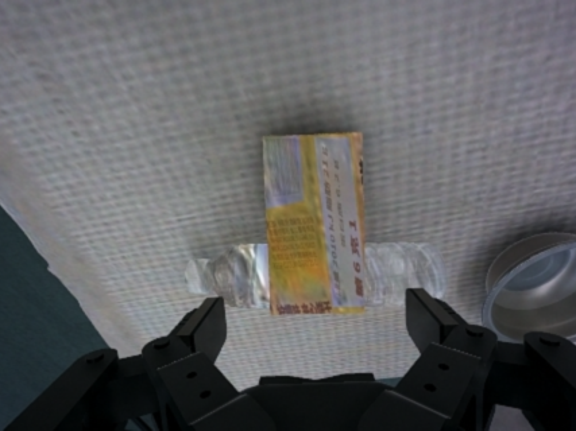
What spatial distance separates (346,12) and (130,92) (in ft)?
0.52

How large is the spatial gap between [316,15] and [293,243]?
151 mm

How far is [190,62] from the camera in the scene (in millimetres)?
211

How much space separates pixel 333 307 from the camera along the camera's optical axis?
0.22m

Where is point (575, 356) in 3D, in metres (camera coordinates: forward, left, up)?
(0.079, -0.077, -0.038)

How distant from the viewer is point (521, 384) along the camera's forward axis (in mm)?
85

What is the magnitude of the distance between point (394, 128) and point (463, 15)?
0.08m

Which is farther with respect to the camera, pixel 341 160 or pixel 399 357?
pixel 399 357

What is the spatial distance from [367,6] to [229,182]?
0.524 ft

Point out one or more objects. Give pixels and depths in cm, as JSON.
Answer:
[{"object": "yellow box", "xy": [298, 225], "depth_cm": 21.9}]

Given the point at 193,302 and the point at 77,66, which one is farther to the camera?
the point at 193,302

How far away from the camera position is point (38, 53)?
0.21 meters

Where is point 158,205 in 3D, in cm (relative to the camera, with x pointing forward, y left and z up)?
(27.3, 11.4, 0.9)

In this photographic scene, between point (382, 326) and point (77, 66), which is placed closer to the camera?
point (77, 66)

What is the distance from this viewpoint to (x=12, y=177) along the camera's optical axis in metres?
0.26

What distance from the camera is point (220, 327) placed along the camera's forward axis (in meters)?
0.14

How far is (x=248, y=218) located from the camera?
0.28 metres

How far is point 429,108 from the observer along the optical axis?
22.0 cm
